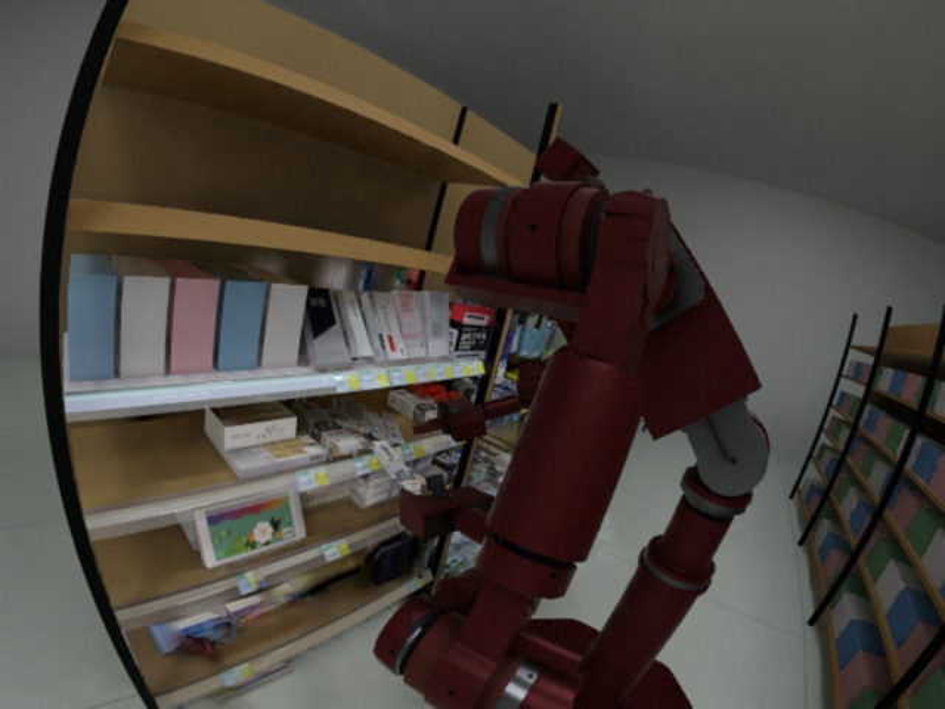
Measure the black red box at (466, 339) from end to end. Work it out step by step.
True span ≈ 14.7 cm
Endpoints: (463, 360), (473, 305)
Apparent span = sqrt((473 - 463)^2 + (360 - 305)^2) = 56 px
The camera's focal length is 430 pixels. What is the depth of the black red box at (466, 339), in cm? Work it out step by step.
Distance = focal length * true span / apparent span = 430 * 14.7 / 56 = 112.9 cm
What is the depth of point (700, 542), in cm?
56.1
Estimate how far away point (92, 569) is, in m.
0.41
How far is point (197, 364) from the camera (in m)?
0.58
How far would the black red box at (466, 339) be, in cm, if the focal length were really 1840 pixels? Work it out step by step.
Distance = focal length * true span / apparent span = 1840 * 14.7 / 56 = 483.0 cm
